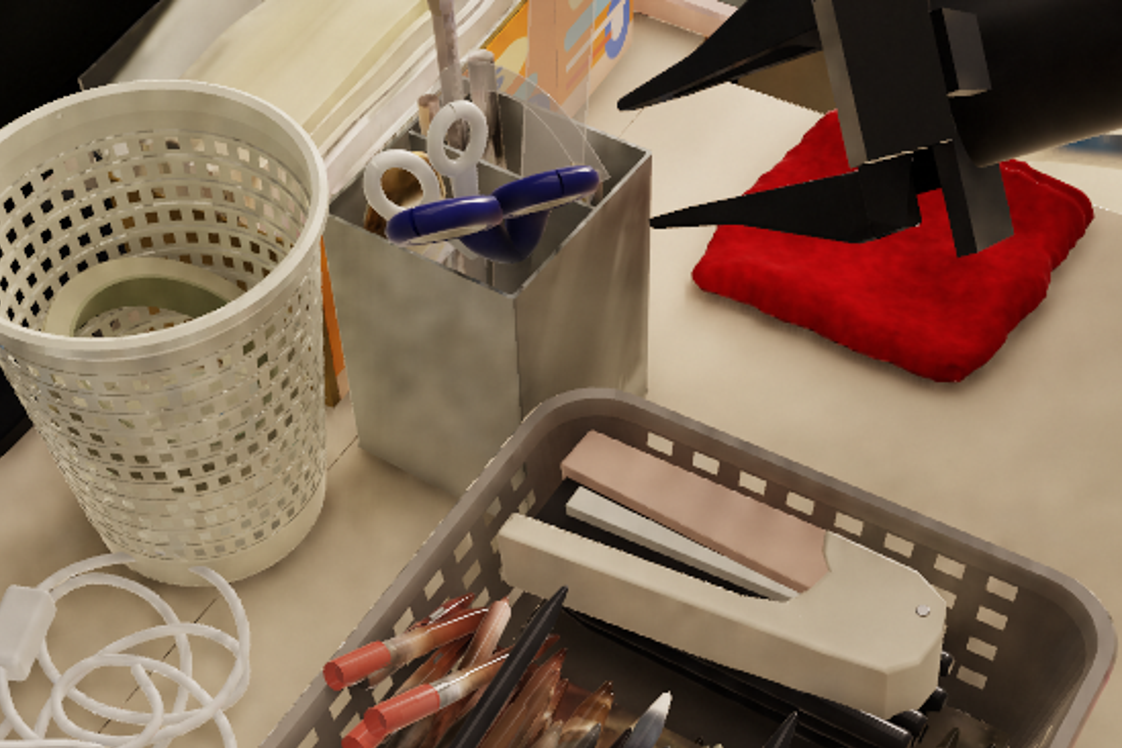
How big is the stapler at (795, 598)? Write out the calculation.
Real span ~ 14.8 cm
Endpoints: (543, 505), (940, 653)
Span in the image = sqrt((940 - 543)**2 + (653 - 505)**2) = 424 px
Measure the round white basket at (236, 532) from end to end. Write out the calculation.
Real span ~ 18.3 cm
Endpoints: (55, 100), (318, 516)
Span in the image = sqrt((318 - 55)**2 + (516 - 100)**2) = 492 px
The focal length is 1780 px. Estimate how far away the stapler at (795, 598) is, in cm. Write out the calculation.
Distance = focal length * real span / span in the image = 1780 * 14.8 / 424 = 62.1 cm
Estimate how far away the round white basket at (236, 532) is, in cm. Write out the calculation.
Distance = focal length * real span / span in the image = 1780 * 18.3 / 492 = 66.2 cm
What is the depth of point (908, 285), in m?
0.762
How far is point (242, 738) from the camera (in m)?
0.661
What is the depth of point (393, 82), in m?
0.738
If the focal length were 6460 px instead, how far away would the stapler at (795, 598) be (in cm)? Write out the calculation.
Distance = focal length * real span / span in the image = 6460 * 14.8 / 424 = 225.5 cm
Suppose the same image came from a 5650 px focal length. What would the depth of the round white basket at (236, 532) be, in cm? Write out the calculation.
Distance = focal length * real span / span in the image = 5650 * 18.3 / 492 = 210.2 cm
